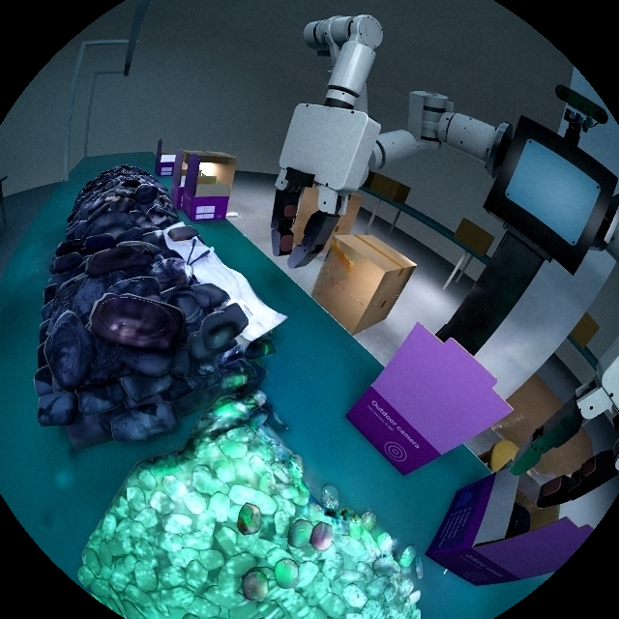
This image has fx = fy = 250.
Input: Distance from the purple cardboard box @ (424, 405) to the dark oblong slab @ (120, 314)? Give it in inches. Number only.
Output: 17.6
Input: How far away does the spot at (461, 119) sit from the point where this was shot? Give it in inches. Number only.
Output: 17.0
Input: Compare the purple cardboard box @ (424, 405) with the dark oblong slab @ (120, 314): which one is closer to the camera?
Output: dark oblong slab
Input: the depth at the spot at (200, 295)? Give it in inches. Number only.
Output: 14.5
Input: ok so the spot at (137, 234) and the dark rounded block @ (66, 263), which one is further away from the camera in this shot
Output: spot at (137, 234)
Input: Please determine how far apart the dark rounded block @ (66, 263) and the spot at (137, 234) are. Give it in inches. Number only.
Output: 7.5
